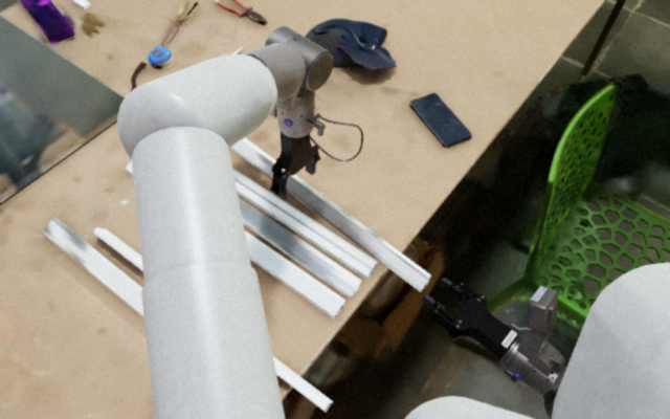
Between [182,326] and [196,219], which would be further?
[196,219]

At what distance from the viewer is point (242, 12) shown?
1.370 meters

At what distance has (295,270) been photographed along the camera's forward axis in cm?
95.3

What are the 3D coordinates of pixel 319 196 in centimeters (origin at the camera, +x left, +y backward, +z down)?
(2.8, -103.4, -2.4)

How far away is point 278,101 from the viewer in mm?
715

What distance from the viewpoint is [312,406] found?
1.482 m

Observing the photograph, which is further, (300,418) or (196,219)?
(300,418)

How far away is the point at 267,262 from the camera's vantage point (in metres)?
0.967

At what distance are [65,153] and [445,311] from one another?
2.533ft

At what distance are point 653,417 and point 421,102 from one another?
3.582 ft

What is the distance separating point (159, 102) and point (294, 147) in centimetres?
44.0

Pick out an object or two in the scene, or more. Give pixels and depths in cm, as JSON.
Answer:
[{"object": "profile", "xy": [334, 245], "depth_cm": 99.0}, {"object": "green plastic chair", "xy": [573, 150], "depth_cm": 124.0}, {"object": "phone", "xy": [431, 105], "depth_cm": 121.3}, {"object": "dark blue cap", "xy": [348, 52], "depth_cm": 122.8}]

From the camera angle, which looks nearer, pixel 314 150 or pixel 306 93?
pixel 306 93

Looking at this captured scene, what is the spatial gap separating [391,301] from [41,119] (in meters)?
0.931

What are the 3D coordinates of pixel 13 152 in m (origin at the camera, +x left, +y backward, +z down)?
(0.620, -1.095, -0.110)

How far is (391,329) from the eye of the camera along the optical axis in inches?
57.98

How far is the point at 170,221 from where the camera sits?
0.431m

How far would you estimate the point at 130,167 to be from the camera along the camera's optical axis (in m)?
1.076
